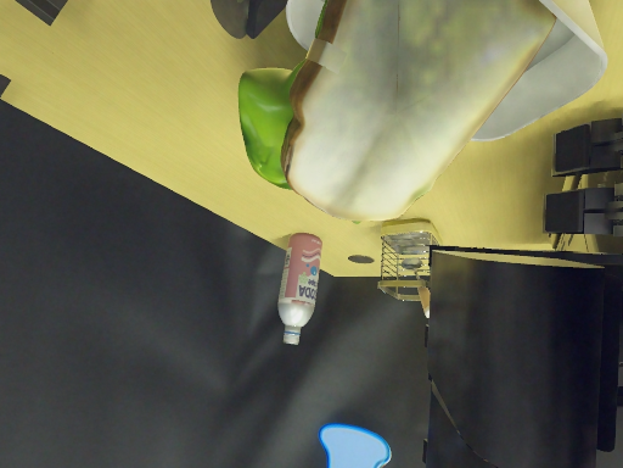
the silver wire basket seen at (392, 233) z distance from camera = 43.5cm
point (606, 40) z distance from camera = 17.6cm
point (523, 161) z distance from camera = 28.4cm
point (291, 223) z distance from camera = 51.2cm
point (76, 273) z distance from camera = 69.7cm
point (6, 204) z distance from camera = 60.2cm
depth of point (40, 444) = 60.1cm
